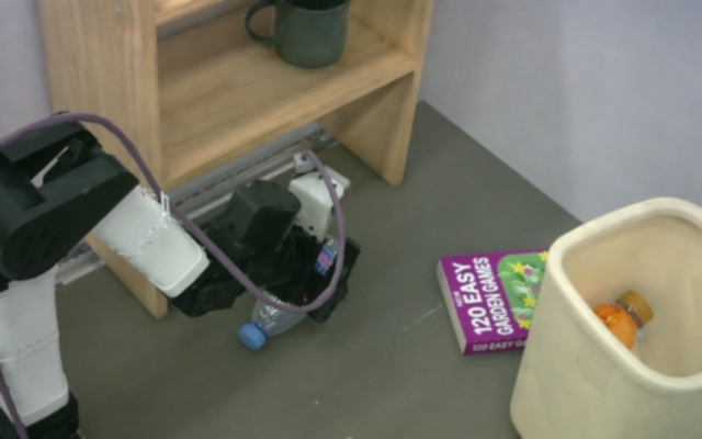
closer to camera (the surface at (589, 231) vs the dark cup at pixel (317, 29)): surface at (589, 231)
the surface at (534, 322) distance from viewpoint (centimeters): 109
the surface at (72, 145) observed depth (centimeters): 86
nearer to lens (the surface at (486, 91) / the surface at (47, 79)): surface at (47, 79)
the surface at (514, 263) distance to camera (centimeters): 135
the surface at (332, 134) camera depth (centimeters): 153
